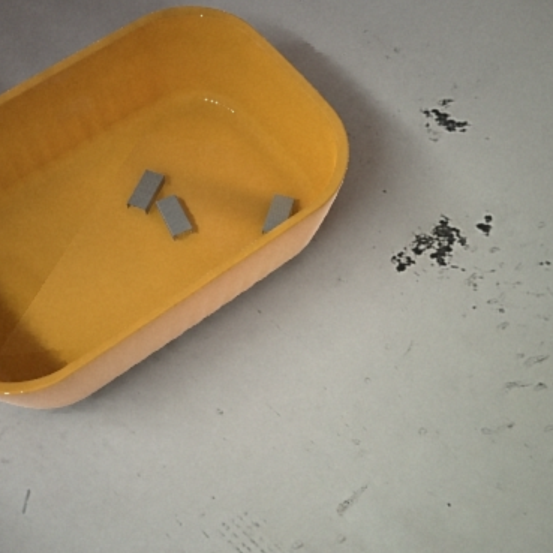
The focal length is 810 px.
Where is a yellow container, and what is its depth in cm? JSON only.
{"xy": [17, 177], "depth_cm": 49.0}
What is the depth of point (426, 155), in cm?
50.7
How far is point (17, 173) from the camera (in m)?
0.488
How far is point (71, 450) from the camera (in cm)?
43.4
